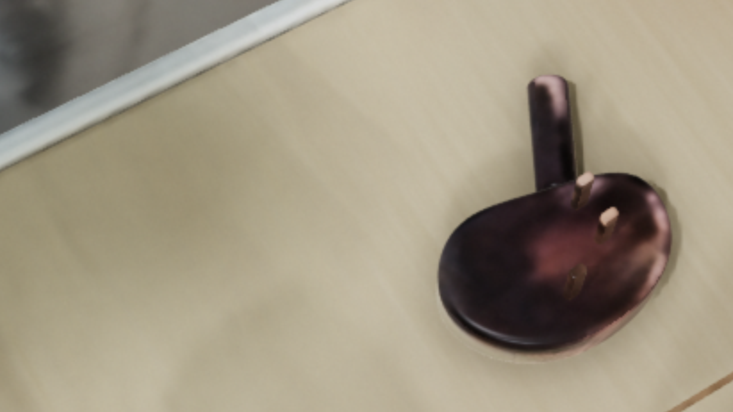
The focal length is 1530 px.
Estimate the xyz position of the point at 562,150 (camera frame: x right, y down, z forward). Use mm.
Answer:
(58, -16, 444)

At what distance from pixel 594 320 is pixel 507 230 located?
3.5 centimetres

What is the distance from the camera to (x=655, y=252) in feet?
1.40

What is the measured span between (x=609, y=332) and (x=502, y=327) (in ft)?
0.10

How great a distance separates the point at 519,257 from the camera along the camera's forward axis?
1.401 ft

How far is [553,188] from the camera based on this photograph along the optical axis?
0.44 metres

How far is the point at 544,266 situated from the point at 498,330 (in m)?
0.02

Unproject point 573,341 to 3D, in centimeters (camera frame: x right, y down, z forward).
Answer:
(5.7, 3.7, 41.9)

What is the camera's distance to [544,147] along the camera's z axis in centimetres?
44.5

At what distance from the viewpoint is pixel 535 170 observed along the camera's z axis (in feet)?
1.46

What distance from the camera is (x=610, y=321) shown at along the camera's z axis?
42.0 centimetres

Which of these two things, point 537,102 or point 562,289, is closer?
point 562,289

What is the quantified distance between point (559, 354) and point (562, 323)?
0.42 inches

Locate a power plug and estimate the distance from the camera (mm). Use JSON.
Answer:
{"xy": [509, 304], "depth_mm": 422}

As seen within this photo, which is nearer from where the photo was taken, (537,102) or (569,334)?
(569,334)

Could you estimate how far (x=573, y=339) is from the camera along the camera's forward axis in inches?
16.47

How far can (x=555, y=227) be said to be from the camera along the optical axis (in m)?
0.43
